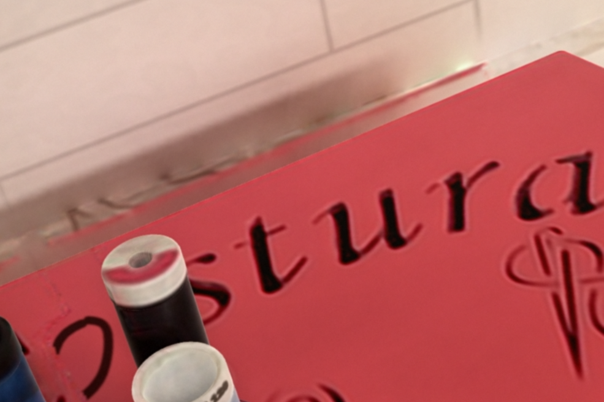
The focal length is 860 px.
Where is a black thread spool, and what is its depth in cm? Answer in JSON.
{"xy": [143, 273], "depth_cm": 18.7}
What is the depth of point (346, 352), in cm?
23.2
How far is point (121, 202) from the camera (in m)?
0.401
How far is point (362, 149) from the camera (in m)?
0.314
